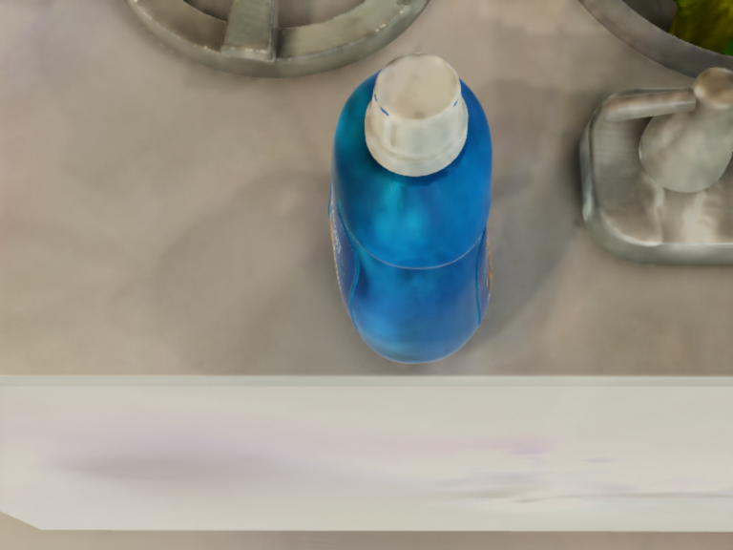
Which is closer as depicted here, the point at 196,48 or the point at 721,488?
the point at 196,48

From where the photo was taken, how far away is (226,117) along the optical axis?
1.265ft

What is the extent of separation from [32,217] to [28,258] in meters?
0.01

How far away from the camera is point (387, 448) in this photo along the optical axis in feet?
1.52

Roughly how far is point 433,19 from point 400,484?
249 millimetres

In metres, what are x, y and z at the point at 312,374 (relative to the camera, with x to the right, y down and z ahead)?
(-0.018, 0.033, 0.352)

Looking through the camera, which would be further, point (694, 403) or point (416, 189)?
point (694, 403)

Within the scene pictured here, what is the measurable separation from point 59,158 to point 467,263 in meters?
0.17

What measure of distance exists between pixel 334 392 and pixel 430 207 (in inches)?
4.96

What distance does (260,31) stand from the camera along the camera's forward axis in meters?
0.37

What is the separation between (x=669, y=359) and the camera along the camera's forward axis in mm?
352

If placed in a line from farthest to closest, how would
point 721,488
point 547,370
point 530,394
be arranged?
1. point 721,488
2. point 530,394
3. point 547,370

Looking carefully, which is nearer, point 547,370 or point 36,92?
point 547,370

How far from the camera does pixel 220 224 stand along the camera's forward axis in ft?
1.22

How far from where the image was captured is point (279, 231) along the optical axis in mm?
370

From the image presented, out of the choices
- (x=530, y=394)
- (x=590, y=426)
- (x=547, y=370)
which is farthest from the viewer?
(x=590, y=426)

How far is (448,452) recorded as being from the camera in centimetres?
46.9

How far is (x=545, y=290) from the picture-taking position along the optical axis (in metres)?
0.36

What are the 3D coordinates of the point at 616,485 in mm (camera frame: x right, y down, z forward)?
(126, 107, 546)

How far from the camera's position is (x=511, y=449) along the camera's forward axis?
0.46 m

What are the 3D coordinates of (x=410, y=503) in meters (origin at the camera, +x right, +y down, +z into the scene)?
(0.025, 0.128, 0.604)

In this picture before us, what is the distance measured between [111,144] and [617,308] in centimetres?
18.5

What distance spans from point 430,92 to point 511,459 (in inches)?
10.87
